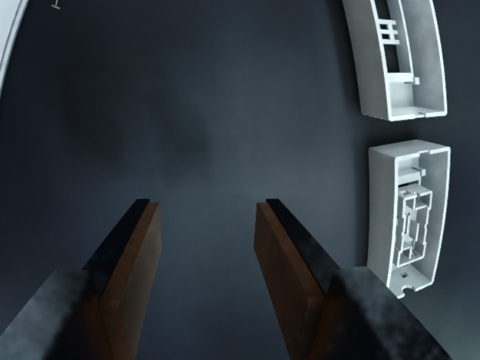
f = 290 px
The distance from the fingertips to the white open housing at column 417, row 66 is 12.1 centimeters.
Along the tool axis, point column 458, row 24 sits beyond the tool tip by 4.6 centimeters.
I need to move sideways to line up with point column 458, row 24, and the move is 14.1 centimeters right.
